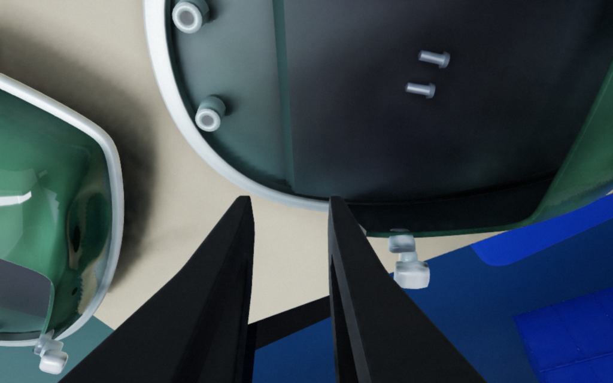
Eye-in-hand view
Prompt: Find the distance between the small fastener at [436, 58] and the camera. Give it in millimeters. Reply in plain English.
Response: Roughly 131 mm from the viewpoint.

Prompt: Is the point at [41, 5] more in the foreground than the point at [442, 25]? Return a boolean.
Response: false

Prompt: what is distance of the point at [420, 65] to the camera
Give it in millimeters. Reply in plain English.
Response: Close to 137 mm.

